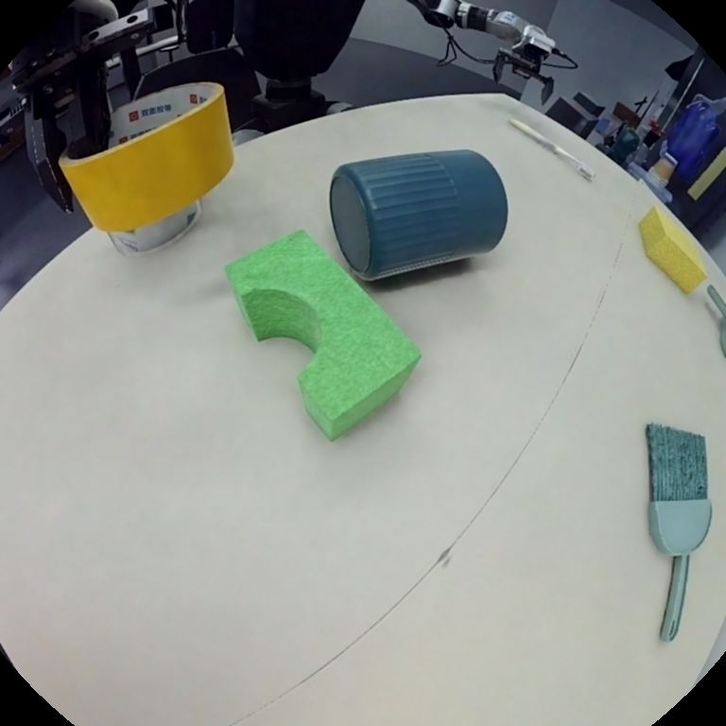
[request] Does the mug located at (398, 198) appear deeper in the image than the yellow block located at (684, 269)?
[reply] no
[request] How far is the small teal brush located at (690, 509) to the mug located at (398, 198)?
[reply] around 341 mm
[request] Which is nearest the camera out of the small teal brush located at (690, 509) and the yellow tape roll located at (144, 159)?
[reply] the yellow tape roll
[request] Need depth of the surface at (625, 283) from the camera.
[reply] around 264 mm
